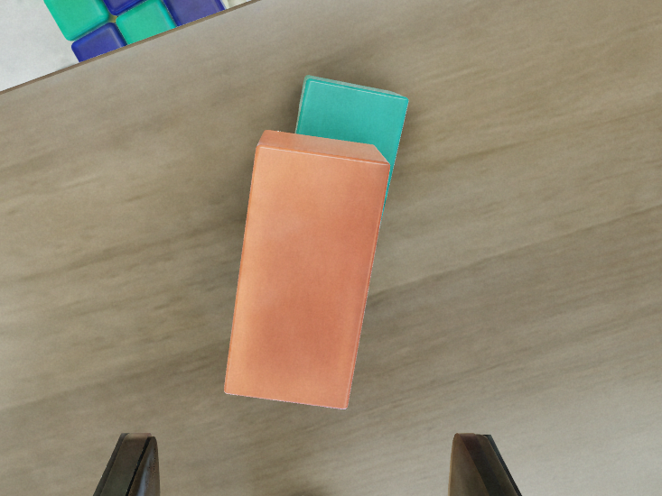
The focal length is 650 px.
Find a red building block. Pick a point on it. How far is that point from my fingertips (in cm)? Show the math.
Where the fingertips would meet: pixel (302, 458), depth: about 13.7 cm
Red building block: pixel (303, 189), depth: about 14.2 cm
Ahead = object depth - fingertip depth = 14.2 - 13.7 = 0.5 cm
Right of the fingertips: about 0.0 cm
Down from the fingertips: about -5.7 cm
Distance = sqrt(ahead^2 + right^2 + down^2) = sqrt(0.5^2 + 0.0^2 + (-5.7)^2) = 5.7 cm
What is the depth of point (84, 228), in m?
0.22
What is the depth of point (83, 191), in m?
0.22
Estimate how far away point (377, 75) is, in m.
0.21
